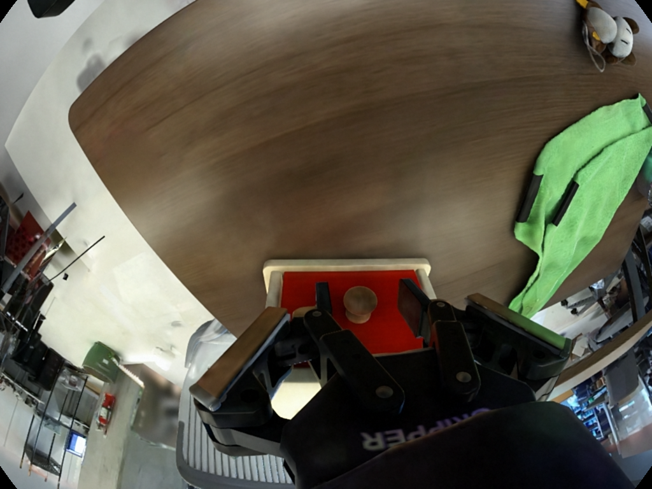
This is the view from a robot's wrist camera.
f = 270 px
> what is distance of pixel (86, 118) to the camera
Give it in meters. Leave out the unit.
0.132
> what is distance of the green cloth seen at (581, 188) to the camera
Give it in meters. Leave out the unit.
0.178
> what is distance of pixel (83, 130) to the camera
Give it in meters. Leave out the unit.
0.137
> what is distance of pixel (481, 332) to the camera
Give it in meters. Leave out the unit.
0.114
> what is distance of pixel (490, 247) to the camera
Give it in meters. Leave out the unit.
0.230
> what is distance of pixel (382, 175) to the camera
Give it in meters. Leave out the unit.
0.182
